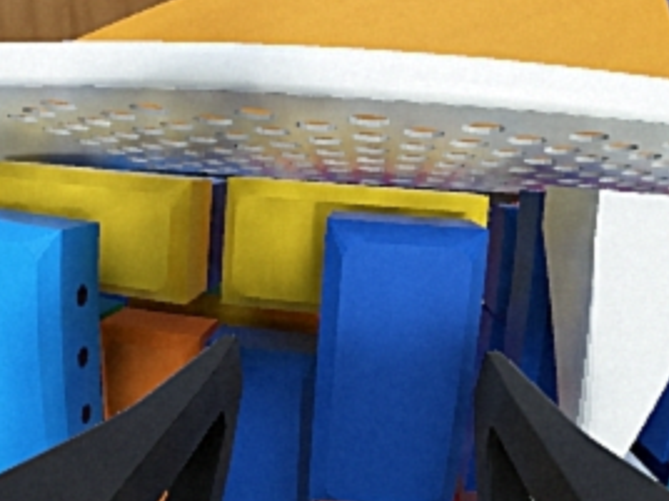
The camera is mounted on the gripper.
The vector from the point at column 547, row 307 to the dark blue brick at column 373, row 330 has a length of 5.1 centimetres.
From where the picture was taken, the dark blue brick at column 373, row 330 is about 10.8 centimetres away.
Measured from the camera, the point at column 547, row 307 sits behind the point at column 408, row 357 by 2.3 centimetres.
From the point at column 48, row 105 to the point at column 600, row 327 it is 12.4 centimetres.
